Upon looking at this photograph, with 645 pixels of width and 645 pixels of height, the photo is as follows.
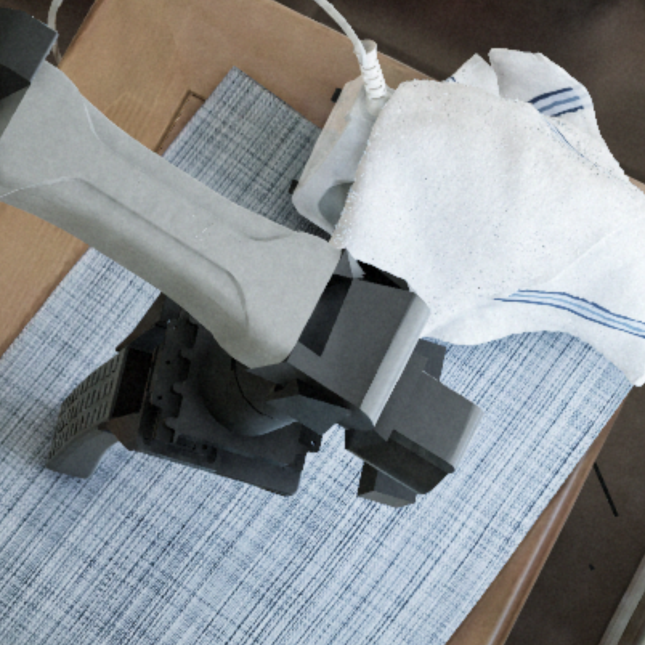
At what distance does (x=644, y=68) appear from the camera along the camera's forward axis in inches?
107.27

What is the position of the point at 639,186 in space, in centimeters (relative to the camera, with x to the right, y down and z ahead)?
(20.3, -8.7, 204.5)

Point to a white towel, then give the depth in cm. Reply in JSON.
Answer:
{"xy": [482, 209], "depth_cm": 190.9}

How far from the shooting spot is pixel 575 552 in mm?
2603

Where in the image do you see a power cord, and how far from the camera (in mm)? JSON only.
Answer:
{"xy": [342, 24], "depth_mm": 1890}

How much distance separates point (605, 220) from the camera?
1.894m

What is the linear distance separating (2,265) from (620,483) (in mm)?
772

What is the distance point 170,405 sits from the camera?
173.4cm

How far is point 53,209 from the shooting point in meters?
1.541

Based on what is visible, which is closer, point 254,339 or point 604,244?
point 254,339

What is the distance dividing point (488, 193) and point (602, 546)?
2.494 feet

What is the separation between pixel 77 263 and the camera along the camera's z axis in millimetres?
2013

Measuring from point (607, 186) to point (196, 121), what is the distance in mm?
294

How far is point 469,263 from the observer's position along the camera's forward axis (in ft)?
6.366

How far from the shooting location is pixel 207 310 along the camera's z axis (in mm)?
1572

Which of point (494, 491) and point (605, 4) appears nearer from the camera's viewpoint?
point (494, 491)

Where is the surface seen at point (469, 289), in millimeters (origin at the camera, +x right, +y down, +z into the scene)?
(90, -20, 1957)

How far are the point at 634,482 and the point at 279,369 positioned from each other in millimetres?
1080

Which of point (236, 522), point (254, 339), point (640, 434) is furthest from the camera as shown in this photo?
point (640, 434)
